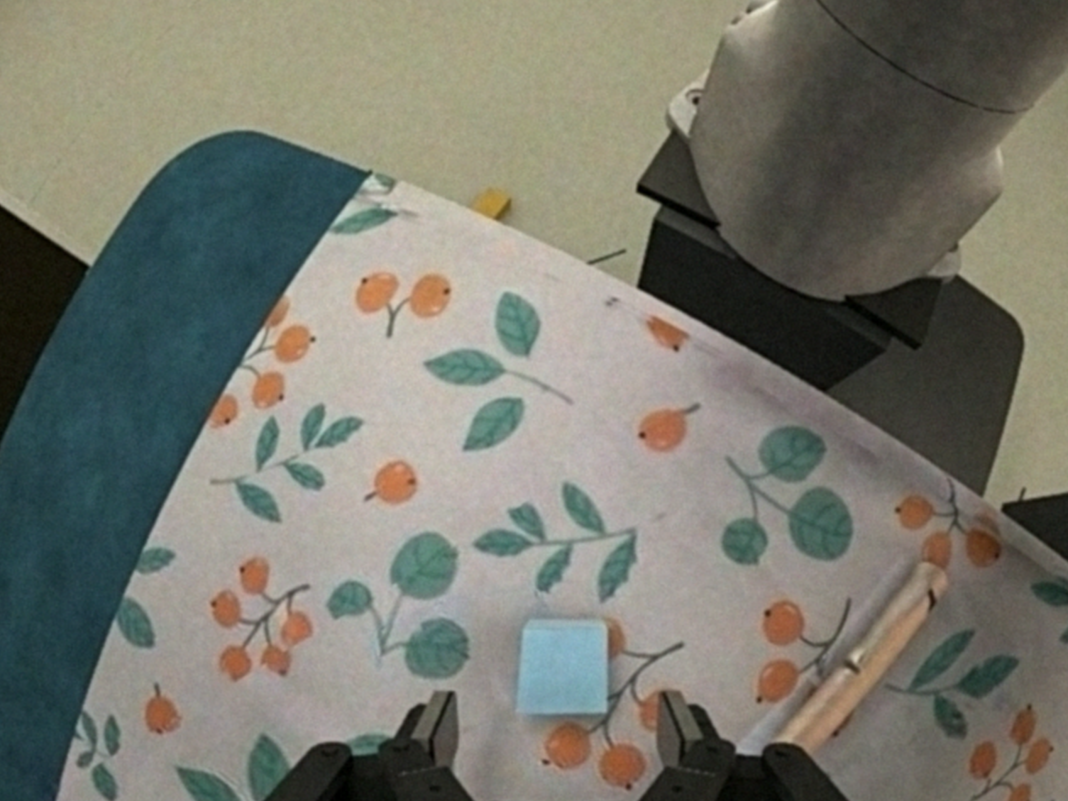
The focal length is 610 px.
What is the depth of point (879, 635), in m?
0.242
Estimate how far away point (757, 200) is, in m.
0.253
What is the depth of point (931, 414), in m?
0.842
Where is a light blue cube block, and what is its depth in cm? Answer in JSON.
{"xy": [569, 662], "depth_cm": 22.4}
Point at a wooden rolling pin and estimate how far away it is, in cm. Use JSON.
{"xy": [814, 715], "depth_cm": 23.7}
